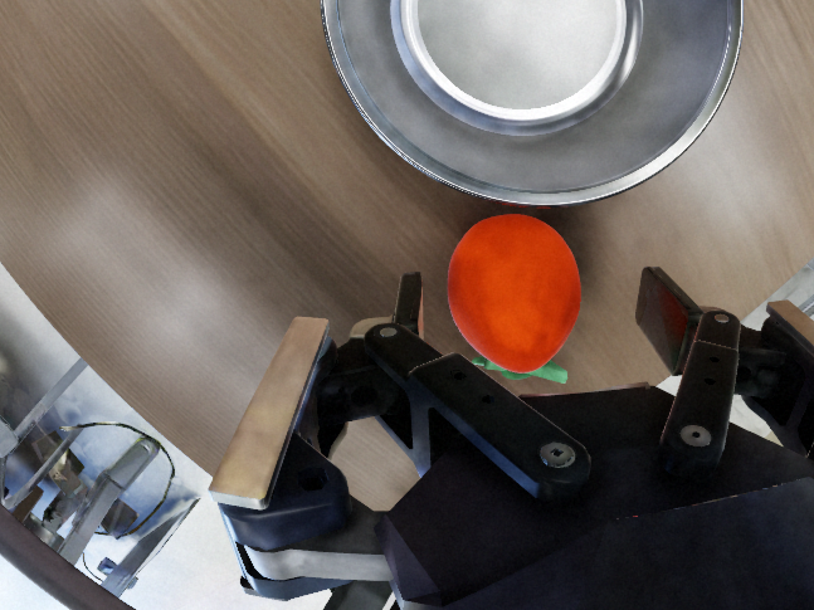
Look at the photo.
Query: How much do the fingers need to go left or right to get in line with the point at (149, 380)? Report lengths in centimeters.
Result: 18.1cm to the left
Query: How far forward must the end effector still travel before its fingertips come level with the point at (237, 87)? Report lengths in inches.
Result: 0.7in
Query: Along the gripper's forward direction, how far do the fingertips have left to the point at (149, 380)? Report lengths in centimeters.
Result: 1.7cm
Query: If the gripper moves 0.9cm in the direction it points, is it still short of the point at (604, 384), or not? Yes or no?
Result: yes
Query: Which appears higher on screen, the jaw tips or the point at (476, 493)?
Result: the jaw tips
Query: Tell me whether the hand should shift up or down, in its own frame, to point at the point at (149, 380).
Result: down
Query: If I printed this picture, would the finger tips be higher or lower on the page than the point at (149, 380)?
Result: higher
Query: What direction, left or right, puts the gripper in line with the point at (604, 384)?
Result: right
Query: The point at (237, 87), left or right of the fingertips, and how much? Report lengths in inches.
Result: 4.3in to the left
